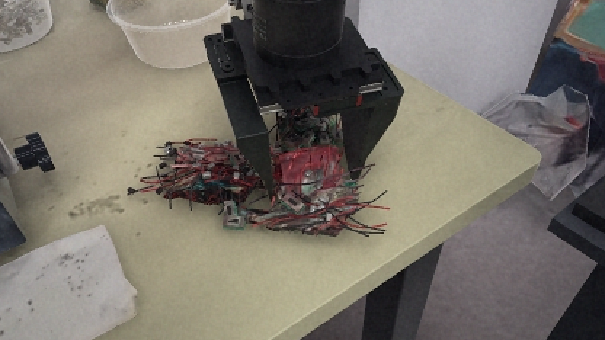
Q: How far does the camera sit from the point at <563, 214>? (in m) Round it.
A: Close to 0.33 metres.
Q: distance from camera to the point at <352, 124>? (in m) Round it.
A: The point at <352, 124> sits about 0.36 metres away.
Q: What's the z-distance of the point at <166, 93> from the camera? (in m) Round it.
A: I'd estimate 0.47 metres.
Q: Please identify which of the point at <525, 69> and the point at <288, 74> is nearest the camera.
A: Should be the point at <288, 74>.
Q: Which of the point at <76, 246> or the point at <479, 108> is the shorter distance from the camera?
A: The point at <76, 246>.
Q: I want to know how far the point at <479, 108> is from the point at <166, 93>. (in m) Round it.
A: Somewhere around 0.87 metres.
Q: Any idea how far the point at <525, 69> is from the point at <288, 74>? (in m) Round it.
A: Looks like 1.02 metres.
